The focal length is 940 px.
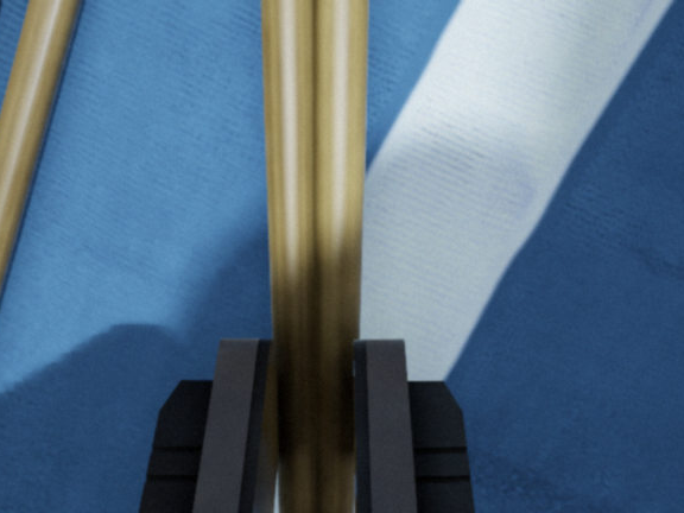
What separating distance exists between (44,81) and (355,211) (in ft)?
0.191

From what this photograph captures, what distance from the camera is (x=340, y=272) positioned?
0.126 metres

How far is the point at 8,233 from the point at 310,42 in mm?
67

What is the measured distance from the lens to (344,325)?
0.422ft

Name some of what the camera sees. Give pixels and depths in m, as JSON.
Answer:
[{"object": "tan wooden chopstick", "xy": [290, 23], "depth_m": 0.118}]

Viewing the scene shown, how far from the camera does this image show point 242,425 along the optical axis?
112mm

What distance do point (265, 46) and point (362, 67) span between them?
0.013 metres

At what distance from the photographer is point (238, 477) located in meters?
0.107

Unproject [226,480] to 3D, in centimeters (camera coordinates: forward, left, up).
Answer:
(10.6, 1.3, -2.5)

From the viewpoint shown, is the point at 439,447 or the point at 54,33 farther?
the point at 54,33

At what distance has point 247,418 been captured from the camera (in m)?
0.113

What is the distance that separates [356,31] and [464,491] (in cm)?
5.8

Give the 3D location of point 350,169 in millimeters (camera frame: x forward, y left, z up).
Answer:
(123, -1, 11)

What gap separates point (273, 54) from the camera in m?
0.119

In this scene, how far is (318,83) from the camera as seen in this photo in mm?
120

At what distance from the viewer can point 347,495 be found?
13.6 cm

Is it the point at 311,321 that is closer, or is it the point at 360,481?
the point at 360,481
